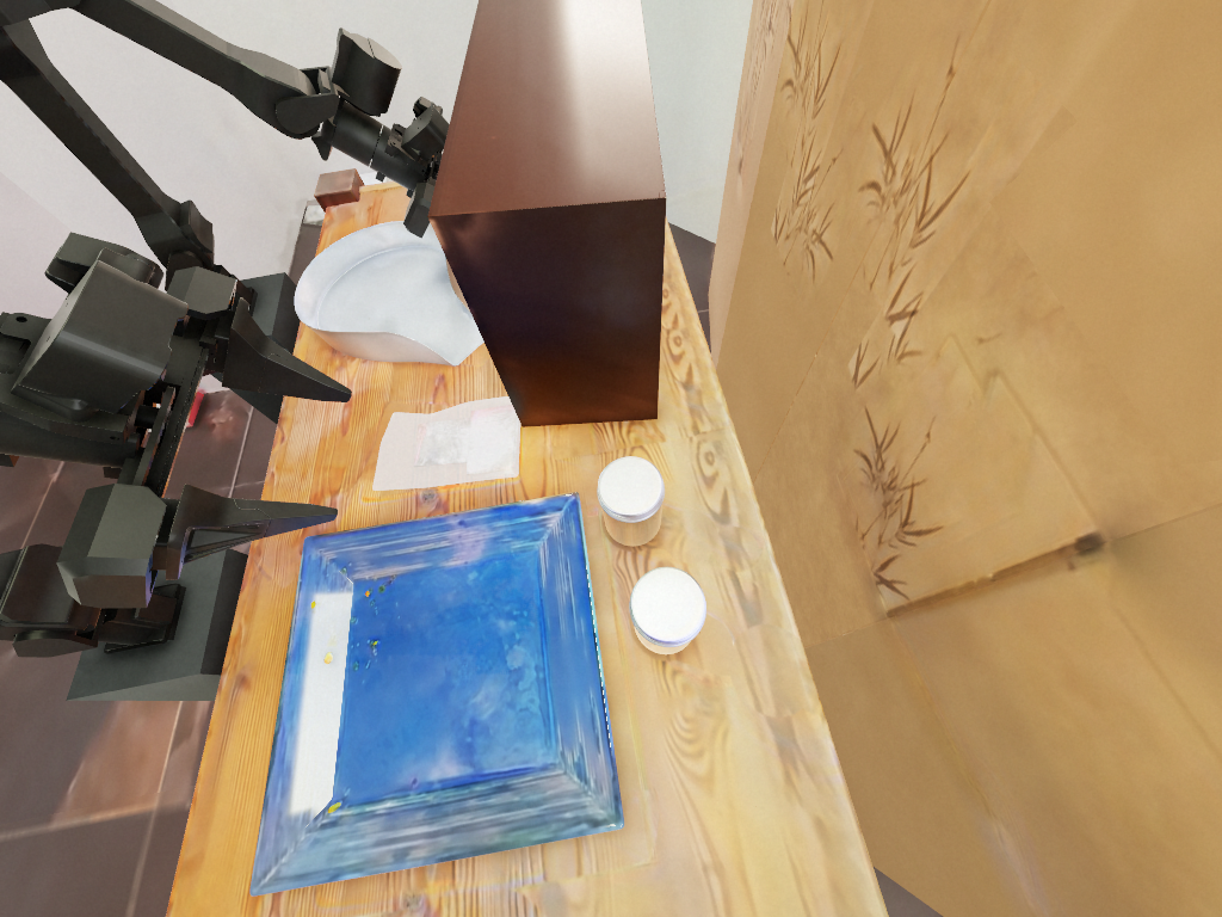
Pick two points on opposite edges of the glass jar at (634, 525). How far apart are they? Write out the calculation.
True span ~ 5.7 cm
Edge pixels: (606, 527), (659, 525)
Apparent span = sqrt((659 - 606)**2 + (527 - 525)**2) = 53 px
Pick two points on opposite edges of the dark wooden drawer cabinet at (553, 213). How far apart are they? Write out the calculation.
True span ~ 17.4 cm
Edge pixels: (428, 213), (665, 213)
Apparent span = 665 - 428 = 237 px
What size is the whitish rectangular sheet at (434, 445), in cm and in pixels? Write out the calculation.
True span ~ 18.4 cm
Edge pixels: (378, 452), (520, 435)
Apparent span = sqrt((520 - 378)**2 + (452 - 435)**2) = 143 px
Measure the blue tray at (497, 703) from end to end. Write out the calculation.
True span ~ 31.5 cm
Edge pixels: (386, 524), (442, 861)
Apparent span = sqrt((442 - 386)**2 + (861 - 524)**2) = 342 px
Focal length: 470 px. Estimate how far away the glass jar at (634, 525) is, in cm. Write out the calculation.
Depth = focal length * true span / apparent span = 470 * 5.7 / 53 = 50.5 cm
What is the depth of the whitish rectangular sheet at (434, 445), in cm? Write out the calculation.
Depth = focal length * true span / apparent span = 470 * 18.4 / 143 = 60.5 cm
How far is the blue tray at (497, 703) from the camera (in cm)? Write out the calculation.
Depth = focal length * true span / apparent span = 470 * 31.5 / 342 = 43.3 cm
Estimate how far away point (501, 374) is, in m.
0.51
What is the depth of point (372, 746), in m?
0.44
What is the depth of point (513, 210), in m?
0.34
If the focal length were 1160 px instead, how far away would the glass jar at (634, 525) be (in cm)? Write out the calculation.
Depth = focal length * true span / apparent span = 1160 * 5.7 / 53 = 124.8 cm
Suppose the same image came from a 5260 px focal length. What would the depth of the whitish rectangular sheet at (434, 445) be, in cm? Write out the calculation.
Depth = focal length * true span / apparent span = 5260 * 18.4 / 143 = 676.8 cm
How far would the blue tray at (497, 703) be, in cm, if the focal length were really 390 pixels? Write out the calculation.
Depth = focal length * true span / apparent span = 390 * 31.5 / 342 = 35.9 cm
